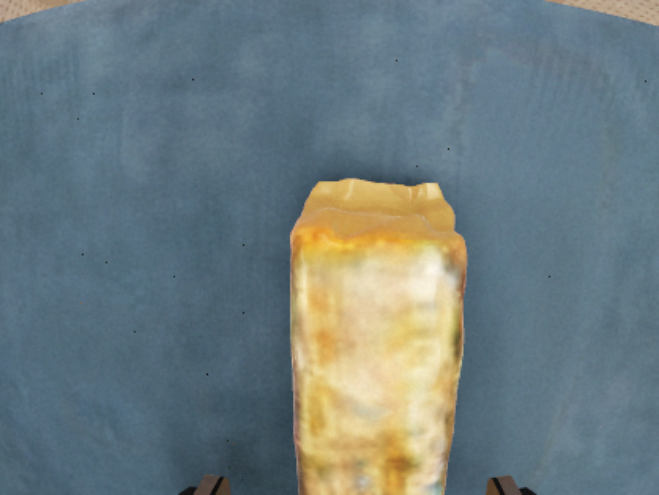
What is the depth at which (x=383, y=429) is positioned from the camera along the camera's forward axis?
125 mm

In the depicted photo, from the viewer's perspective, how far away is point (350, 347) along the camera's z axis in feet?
0.406

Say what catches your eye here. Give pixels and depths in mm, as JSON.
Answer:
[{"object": "golden snack package", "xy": [398, 442], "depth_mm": 125}]

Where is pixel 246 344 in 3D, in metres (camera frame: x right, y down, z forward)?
(-0.035, 0.042, 0.176)

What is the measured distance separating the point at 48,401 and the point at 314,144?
0.200m

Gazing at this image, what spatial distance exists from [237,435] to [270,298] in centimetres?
7.0

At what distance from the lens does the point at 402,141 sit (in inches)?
6.39

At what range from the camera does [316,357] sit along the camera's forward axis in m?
0.126

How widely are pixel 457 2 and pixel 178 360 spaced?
0.200 metres

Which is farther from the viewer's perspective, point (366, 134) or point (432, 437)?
point (366, 134)

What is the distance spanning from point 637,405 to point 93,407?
27.8cm

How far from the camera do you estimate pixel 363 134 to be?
0.535 feet

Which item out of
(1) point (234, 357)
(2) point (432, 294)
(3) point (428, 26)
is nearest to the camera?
(2) point (432, 294)

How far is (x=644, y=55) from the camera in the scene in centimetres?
14.8

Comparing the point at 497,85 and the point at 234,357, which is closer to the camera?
the point at 497,85

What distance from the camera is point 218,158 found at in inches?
6.63

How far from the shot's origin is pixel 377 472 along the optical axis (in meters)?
0.127

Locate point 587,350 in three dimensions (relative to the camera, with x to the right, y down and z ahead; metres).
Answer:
(0.117, 0.051, 0.166)
